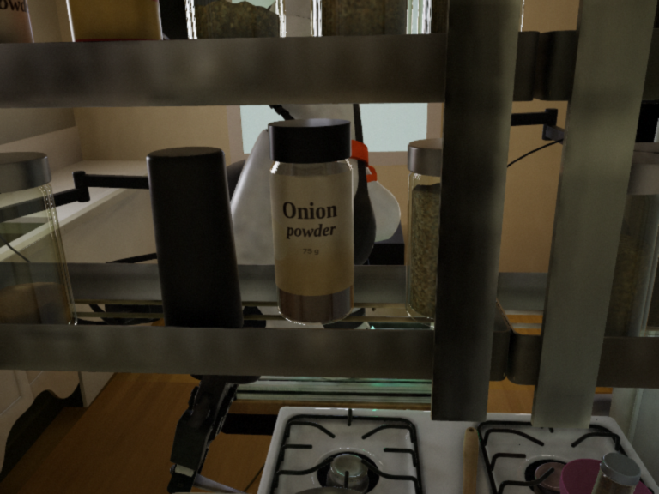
- At what distance from the camera does the spot at <12, 382> appear, in cm? Reply in plain English.
- The distance from the camera to the spot at <12, 382> is 196.5cm.
- At what distance from the camera does the spot at <88, 180> appear, in cm? Reply in plain English.
- The distance from the camera to the spot at <88, 180> is 121.3cm.
- At what distance from the camera does the black lid jar seen at <314, 212> appear, in cm? Reply in plain English.
- The distance from the camera to the black lid jar seen at <314, 212> is 25.8cm.
- At what distance from the camera does the wooden spoon seen at <470, 457> appear, in cm? Reply in plain English.
- The distance from the camera to the wooden spoon seen at <470, 457> is 84.5cm.
- At what distance from the camera does the stove grate seen at <275, 483> appear, in cm? Reply in plain English.
- The distance from the camera to the stove grate seen at <275, 483> is 81.8cm.
- At what distance from the camera does the spot at <8, 57> appear, in cm? Reply in plain English.
- The distance from the camera to the spot at <8, 57> is 21.2cm.
